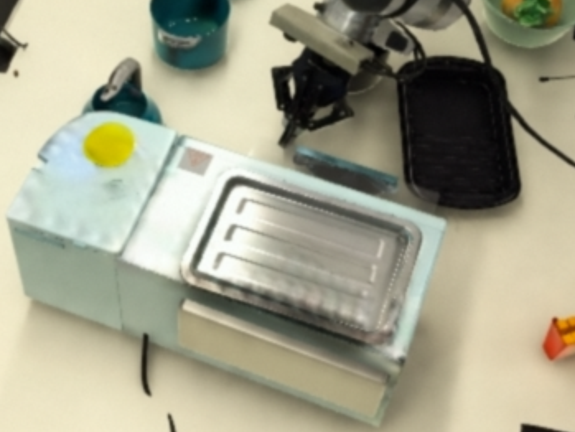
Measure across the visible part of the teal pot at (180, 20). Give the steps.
Real span ≈ 11.1 cm
Edge pixels: (151, 19), (228, 19)
Span in the image = 228 - 151 = 77 px
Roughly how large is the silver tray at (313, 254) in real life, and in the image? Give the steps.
Real span ≈ 23.0 cm
Edge pixels: (199, 220), (406, 287)
Span in the image = sqrt((406 - 199)^2 + (287 - 220)^2) = 218 px
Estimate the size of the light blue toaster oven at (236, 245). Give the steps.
Real span ≈ 44.8 cm
Edge pixels: (31, 169), (419, 313)
Span in the image = sqrt((419 - 31)^2 + (313 - 169)^2) = 414 px
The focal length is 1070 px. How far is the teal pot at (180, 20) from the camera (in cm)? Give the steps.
Distance from the camera = focal length * real span / span in the image = 1070 * 11.1 / 77 = 154.2 cm
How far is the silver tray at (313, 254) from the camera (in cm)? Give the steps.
Distance from the camera = focal length * real span / span in the image = 1070 * 23.0 / 218 = 112.9 cm
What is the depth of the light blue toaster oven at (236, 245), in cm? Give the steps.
Distance from the camera = focal length * real span / span in the image = 1070 * 44.8 / 414 = 115.8 cm
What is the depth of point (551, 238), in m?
1.400
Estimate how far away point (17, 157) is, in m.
1.454
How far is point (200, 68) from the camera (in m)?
1.537
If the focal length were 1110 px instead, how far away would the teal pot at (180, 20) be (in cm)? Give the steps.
Distance from the camera = focal length * real span / span in the image = 1110 * 11.1 / 77 = 160.0 cm
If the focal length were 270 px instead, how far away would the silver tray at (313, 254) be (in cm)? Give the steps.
Distance from the camera = focal length * real span / span in the image = 270 * 23.0 / 218 = 28.5 cm
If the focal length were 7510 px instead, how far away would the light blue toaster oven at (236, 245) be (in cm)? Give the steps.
Distance from the camera = focal length * real span / span in the image = 7510 * 44.8 / 414 = 812.7 cm
